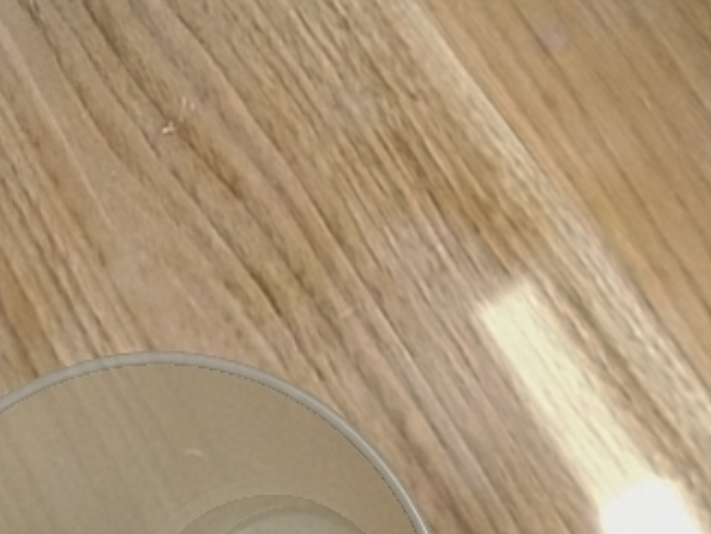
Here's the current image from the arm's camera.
How far into the scene is the spot at 677,406, counting from the camera (inches)? 9.2
Checking: how far is the spot at 598,86 from my camera right now (inches)? 10.3
what depth is the spot at 345,192 at
[inches] 10.4
Now find how far the spot at 581,328 is from the spot at 677,406. [inches] 1.2
depth from camera for the spot at 531,114
[inches] 10.3
